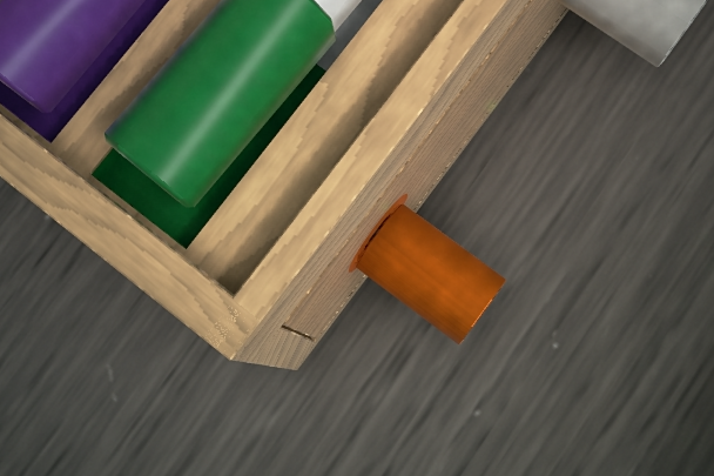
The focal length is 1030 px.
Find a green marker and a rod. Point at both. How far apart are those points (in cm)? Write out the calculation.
Green marker: pixel (256, 42), depth: about 16.9 cm
Rod: pixel (419, 274), depth: about 20.3 cm
Gap across the image: about 5.0 cm
Depth gap = 20.3 - 16.9 = 3.4 cm
Distance = sqrt(gap across the image^2 + depth gap^2) = sqrt(5.0^2 + 3.4^2) = 6.0 cm
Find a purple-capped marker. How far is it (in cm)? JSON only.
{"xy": [41, 24], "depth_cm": 17.2}
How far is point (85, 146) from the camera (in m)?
0.179
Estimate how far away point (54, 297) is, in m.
0.245
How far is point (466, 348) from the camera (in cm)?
23.6
